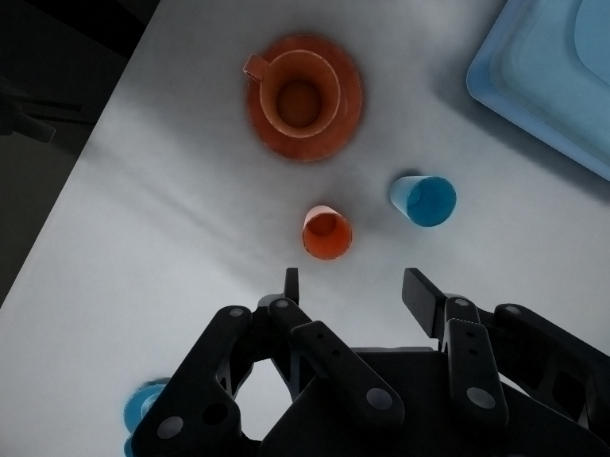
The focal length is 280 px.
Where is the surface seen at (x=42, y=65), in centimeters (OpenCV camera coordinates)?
(-65.8, -40.9, 69.4)

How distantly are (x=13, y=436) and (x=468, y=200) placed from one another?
0.586 meters

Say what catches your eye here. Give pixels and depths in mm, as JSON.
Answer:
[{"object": "orange cup", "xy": [298, 101], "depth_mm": 239}, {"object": "blue cup", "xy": [424, 209], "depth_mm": 254}]

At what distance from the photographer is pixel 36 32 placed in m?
0.674

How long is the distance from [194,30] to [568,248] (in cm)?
42.1

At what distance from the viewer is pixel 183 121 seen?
0.803 feet

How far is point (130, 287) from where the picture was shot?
286mm

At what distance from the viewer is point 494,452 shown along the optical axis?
0.202 feet

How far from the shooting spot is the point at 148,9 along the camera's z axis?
2.209ft

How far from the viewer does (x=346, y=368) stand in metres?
0.075

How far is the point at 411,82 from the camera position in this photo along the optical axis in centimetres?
24.4

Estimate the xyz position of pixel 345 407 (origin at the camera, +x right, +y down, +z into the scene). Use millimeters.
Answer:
(10, 45, 69)

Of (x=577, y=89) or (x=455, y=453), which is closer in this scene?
(x=455, y=453)

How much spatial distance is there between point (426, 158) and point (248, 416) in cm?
35.9

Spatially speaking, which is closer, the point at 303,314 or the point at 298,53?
the point at 303,314

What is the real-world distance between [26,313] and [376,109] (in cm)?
40.8

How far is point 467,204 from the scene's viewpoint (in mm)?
277

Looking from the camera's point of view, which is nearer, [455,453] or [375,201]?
[455,453]
